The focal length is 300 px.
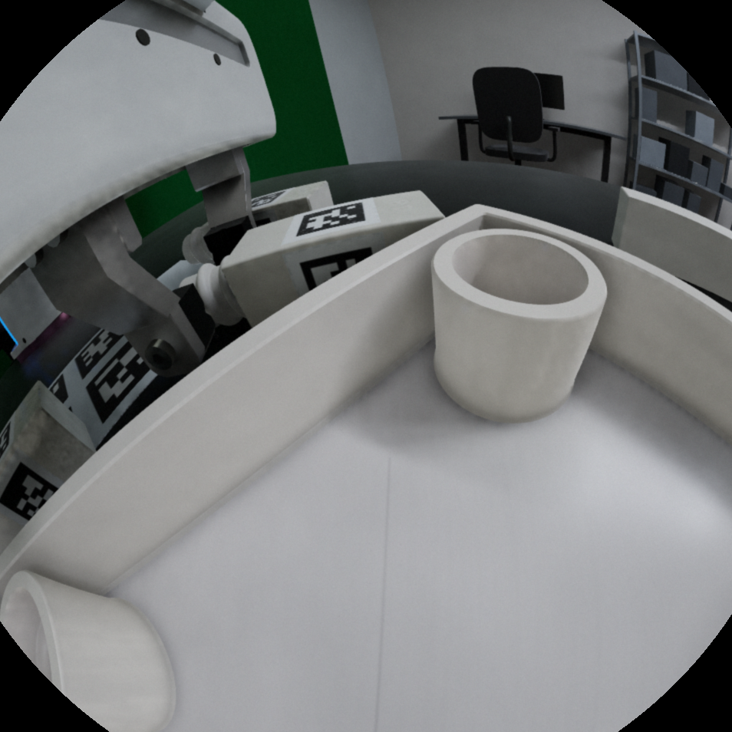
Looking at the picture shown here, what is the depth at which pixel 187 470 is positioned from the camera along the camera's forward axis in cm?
4.4

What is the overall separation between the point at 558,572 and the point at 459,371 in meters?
0.040

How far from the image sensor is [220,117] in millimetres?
62

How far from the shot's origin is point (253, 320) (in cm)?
8.9

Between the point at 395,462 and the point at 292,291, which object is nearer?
the point at 395,462

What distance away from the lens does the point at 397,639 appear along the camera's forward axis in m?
0.032

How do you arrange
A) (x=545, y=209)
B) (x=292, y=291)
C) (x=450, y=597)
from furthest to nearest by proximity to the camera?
(x=545, y=209)
(x=292, y=291)
(x=450, y=597)

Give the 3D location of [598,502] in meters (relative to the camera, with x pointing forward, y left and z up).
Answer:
(0.038, -0.041, -0.023)

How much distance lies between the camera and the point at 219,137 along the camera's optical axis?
6.4 centimetres

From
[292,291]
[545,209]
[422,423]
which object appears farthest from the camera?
[545,209]

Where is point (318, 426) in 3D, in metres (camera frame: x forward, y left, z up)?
(0.061, 0.010, -0.012)

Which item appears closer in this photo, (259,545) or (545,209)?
(259,545)

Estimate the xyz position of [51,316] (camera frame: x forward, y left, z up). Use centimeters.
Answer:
(19.8, 33.7, 5.5)

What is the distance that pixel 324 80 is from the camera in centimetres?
90.2

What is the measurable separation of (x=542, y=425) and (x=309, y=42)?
5.101 feet

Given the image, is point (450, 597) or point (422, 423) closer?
point (450, 597)

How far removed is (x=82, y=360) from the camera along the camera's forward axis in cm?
13.0

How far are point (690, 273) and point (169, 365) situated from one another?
0.645 feet

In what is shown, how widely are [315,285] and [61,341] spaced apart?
0.279m

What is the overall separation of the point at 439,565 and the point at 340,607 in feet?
0.056

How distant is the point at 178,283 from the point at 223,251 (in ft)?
0.256

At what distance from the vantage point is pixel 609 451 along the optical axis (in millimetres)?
44

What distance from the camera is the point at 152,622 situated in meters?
0.034
